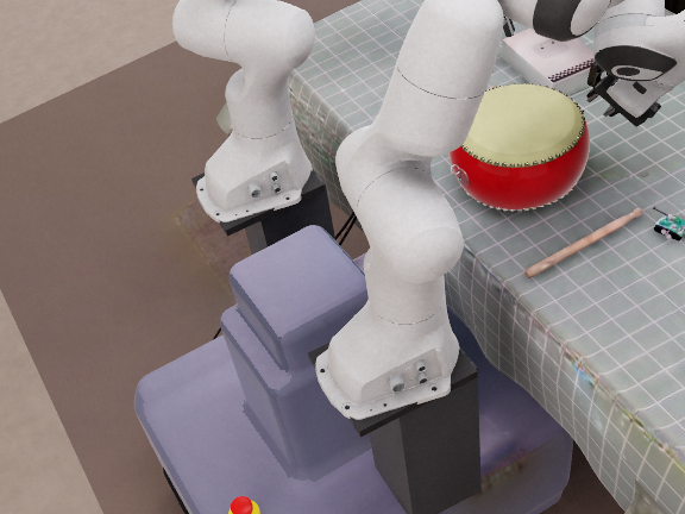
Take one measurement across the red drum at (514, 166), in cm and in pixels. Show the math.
Actual span: about 23.2 cm
Opposite edges: (490, 208), (558, 90)
Span in pixels = sqrt((558 - 490)^2 + (208 - 90)^2) = 136 px
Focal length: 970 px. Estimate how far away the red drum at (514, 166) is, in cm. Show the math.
Depth = focal length * actual span / span in pixels = 970 * 23.2 / 136 = 165.5 cm
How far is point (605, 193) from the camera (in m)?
1.66
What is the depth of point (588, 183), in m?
1.69
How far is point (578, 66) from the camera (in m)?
1.83
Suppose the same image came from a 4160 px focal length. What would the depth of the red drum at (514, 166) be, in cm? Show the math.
Depth = focal length * actual span / span in pixels = 4160 * 23.2 / 136 = 709.6 cm
